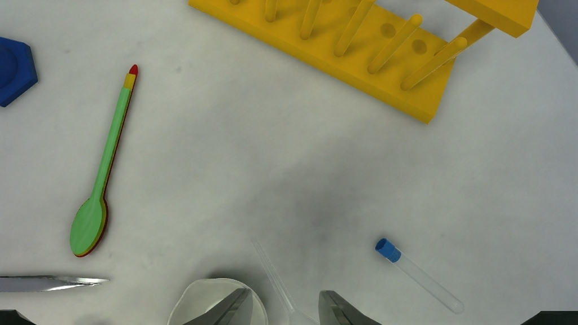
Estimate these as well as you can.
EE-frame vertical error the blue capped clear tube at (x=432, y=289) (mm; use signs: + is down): +92
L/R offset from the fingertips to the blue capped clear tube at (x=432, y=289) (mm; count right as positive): +115
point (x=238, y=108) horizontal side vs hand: left
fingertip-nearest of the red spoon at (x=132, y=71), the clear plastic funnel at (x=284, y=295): clear plastic funnel
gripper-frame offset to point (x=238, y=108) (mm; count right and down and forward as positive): (-41, -28, +150)
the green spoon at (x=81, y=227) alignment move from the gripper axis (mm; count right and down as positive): (-146, +34)
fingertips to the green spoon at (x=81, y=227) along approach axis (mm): 75
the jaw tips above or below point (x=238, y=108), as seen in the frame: below
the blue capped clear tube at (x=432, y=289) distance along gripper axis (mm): 68
